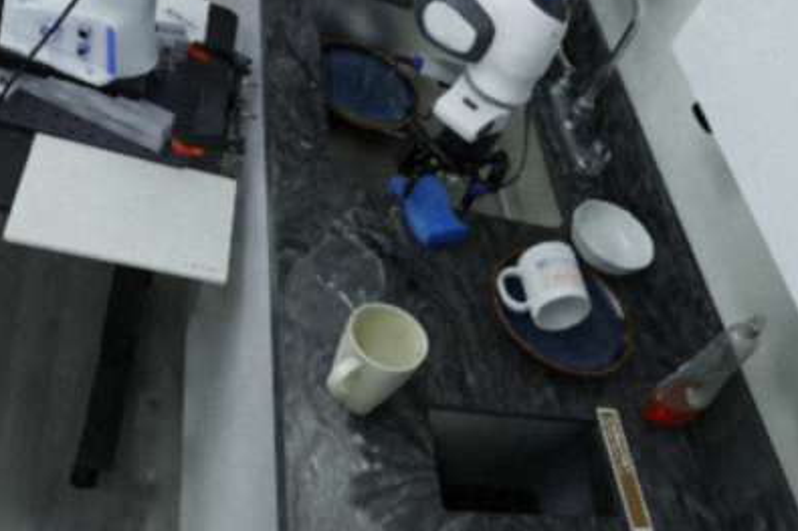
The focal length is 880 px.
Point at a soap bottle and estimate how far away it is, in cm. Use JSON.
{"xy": [700, 390], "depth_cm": 116.3}
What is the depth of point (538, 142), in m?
1.55
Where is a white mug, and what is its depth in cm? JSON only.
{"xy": [552, 273], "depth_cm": 118.2}
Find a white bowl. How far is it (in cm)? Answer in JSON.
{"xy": [607, 229], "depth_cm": 142.2}
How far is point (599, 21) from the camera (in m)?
1.68
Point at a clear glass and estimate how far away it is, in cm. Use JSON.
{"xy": [320, 309], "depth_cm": 99.8}
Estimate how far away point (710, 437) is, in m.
1.23
